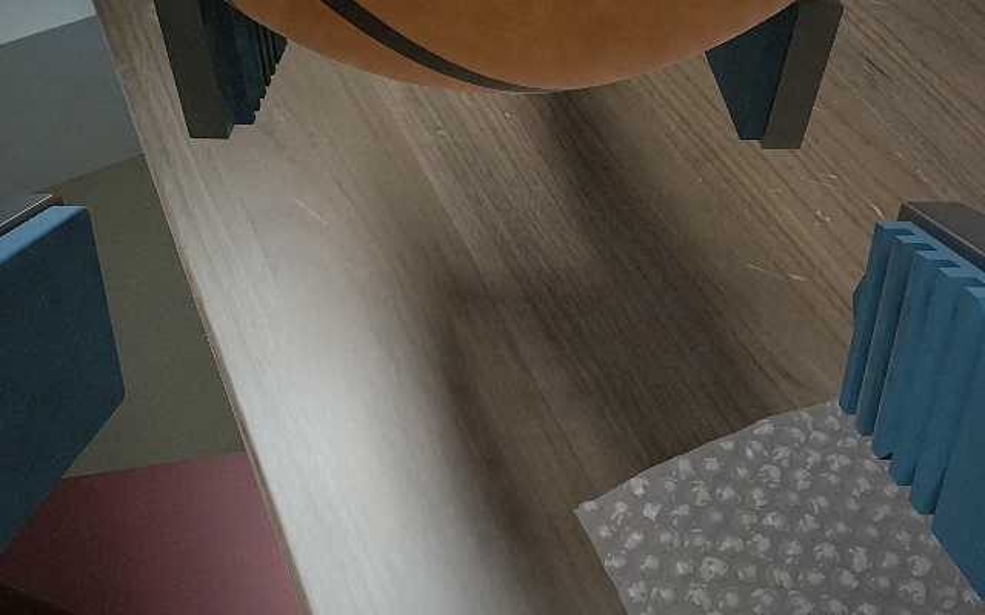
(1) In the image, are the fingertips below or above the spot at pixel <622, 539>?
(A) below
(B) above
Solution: (B) above
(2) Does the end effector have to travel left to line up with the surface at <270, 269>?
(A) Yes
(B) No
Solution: (A) Yes
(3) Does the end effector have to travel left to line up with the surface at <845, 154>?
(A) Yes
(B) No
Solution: (B) No
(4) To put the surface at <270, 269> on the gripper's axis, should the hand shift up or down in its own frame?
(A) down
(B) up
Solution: (A) down
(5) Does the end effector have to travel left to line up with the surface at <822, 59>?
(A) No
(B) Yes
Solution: (A) No
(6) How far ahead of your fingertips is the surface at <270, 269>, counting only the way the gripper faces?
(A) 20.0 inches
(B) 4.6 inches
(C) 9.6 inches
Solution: (C) 9.6 inches
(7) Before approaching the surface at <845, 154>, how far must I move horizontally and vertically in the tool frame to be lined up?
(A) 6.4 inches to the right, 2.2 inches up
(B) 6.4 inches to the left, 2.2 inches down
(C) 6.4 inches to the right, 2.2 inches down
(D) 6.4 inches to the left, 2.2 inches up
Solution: (C) 6.4 inches to the right, 2.2 inches down
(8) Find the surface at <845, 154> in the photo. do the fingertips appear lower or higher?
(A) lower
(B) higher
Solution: (A) lower
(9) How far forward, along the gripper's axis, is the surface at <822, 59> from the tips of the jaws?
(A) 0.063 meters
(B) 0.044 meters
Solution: (B) 0.044 meters
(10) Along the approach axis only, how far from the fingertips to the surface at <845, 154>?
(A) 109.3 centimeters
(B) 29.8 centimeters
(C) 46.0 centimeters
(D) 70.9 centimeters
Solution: (B) 29.8 centimeters
